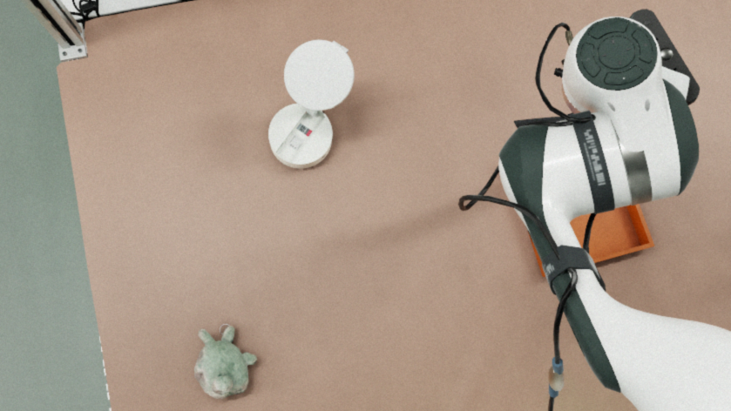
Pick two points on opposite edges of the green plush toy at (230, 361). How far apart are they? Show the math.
Real span ≈ 9.3 cm
Edges: (196, 358), (251, 364)
Span in pixels = sqrt((251 - 196)^2 + (364 - 358)^2) = 55 px
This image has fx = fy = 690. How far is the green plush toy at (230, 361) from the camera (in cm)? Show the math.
Distance = focal length * real span / span in pixels = 690 * 9.3 / 55 = 116.7 cm
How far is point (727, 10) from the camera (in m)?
1.484
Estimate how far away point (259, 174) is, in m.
1.295
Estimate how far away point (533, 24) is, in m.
1.434
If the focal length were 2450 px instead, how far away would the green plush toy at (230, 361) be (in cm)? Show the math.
Distance = focal length * real span / span in pixels = 2450 * 9.3 / 55 = 414.3 cm
